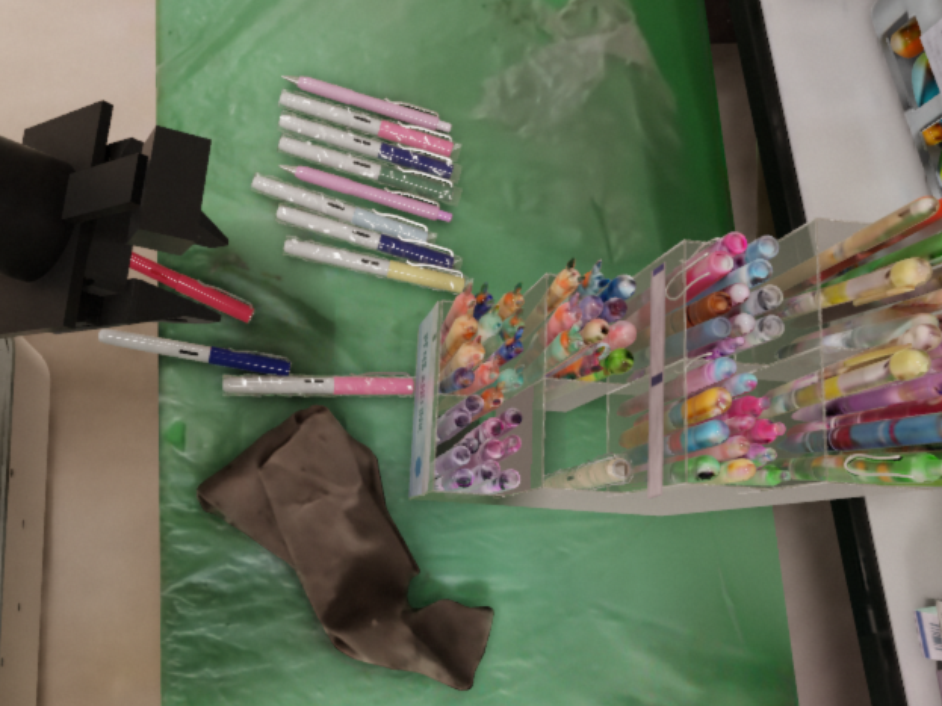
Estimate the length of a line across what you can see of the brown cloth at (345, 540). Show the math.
Physical span ~ 22.5 cm
Opposite edges: (252, 443), (474, 676)
Apparent span = sqrt((474 - 252)**2 + (676 - 443)**2) = 322 px
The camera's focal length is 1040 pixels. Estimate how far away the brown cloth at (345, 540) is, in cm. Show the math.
Distance from the camera = focal length * physical span / apparent span = 1040 * 22.5 / 322 = 72.7 cm
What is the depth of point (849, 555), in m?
0.647
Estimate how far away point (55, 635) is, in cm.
116.4
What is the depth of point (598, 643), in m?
0.744
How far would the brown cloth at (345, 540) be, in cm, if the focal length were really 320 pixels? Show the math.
Distance from the camera = focal length * physical span / apparent span = 320 * 22.5 / 322 = 22.4 cm
